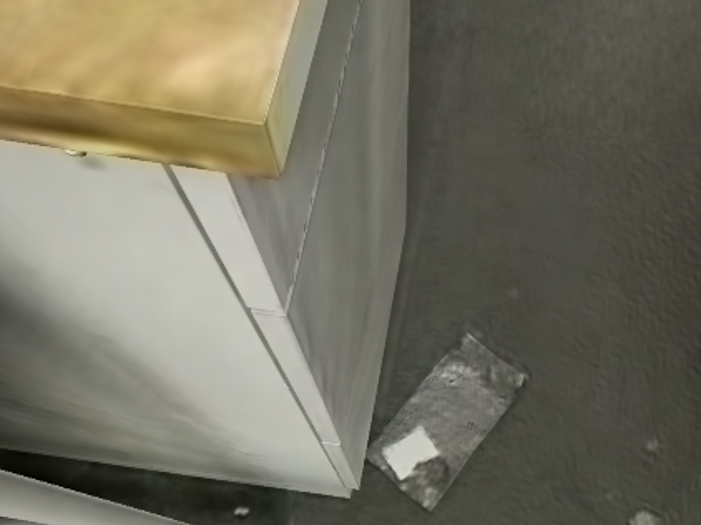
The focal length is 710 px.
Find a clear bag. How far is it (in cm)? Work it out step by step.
Pixel: (437, 424)
Edges: (395, 484), (495, 355)
Span in the image = sqrt((495 - 395)^2 + (484 - 355)^2) = 163 px
Actual span ≈ 24.1 cm
Distance from the camera = focal length * actual span / span in the image = 710 * 24.1 / 163 = 105.0 cm
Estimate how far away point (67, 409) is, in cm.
62.1
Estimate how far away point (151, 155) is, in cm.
19.0
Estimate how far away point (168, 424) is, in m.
0.624
